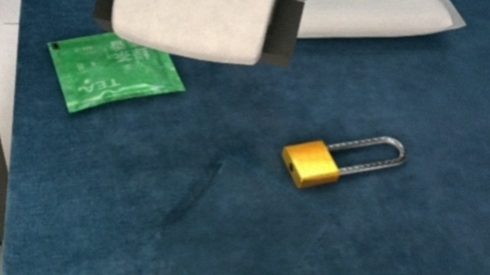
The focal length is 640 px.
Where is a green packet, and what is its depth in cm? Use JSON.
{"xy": [118, 60], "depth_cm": 54.7}
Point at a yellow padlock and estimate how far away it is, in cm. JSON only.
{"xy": [302, 168], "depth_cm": 48.2}
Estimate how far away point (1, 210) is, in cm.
112.7
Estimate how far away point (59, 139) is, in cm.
50.1
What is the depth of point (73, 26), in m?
0.582
